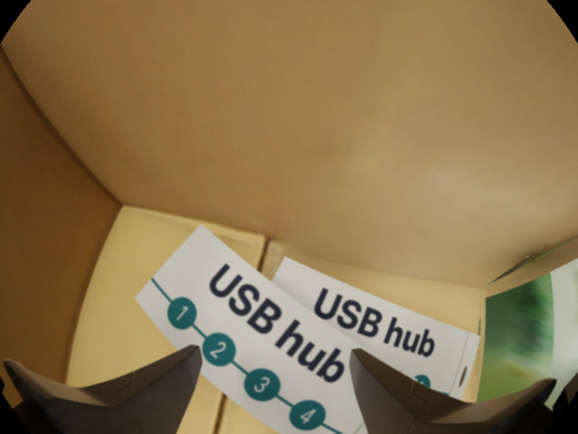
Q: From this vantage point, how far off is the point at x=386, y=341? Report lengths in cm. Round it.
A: Close to 13 centimeters.
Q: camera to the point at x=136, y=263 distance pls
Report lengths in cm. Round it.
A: The point at x=136, y=263 sits about 17 centimeters away.
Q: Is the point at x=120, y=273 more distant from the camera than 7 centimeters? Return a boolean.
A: True
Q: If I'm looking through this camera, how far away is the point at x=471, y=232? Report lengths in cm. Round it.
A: 10 centimeters.
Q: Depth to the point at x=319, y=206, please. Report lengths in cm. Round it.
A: It's 11 centimeters away.
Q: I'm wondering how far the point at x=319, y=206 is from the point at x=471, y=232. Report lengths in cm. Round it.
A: Close to 9 centimeters.
